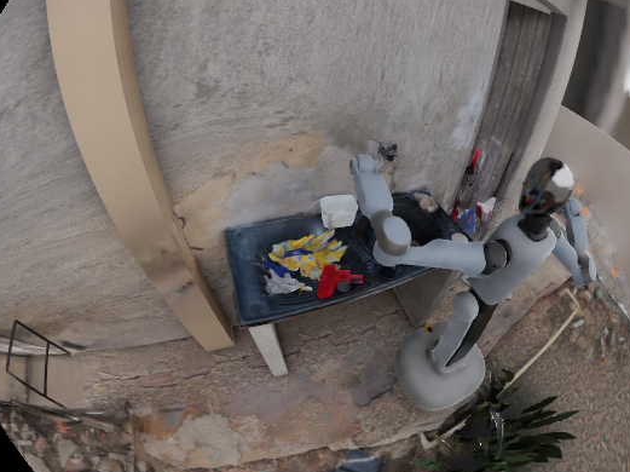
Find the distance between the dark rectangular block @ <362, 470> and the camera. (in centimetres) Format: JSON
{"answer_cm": 132}
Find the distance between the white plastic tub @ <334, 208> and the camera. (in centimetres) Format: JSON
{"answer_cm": 138}
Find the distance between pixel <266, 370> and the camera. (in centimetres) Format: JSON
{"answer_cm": 166}
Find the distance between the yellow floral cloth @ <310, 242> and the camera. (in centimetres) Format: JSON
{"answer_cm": 137}
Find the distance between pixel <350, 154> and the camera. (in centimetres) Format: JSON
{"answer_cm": 120}
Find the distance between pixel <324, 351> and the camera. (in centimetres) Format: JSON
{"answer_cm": 176}
